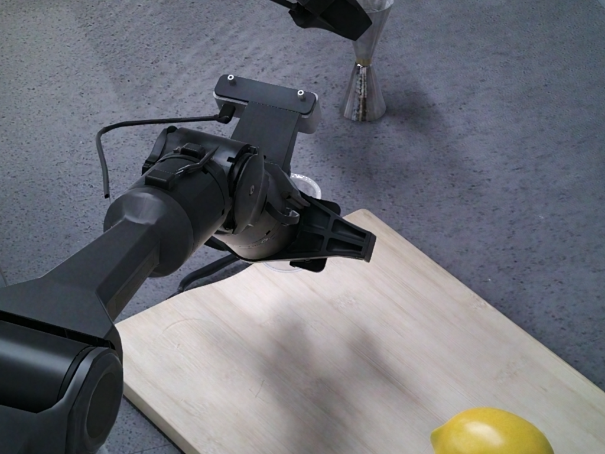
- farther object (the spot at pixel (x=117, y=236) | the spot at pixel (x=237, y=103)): The spot at pixel (x=237, y=103)
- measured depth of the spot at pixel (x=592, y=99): 1.94 m
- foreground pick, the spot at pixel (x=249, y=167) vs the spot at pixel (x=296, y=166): The spot at pixel (x=249, y=167)
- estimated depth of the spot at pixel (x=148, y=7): 2.04 m
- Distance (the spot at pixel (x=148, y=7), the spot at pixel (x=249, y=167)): 0.68 m
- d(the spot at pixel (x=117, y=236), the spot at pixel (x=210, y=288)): 0.40 m
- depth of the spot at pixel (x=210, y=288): 1.69 m
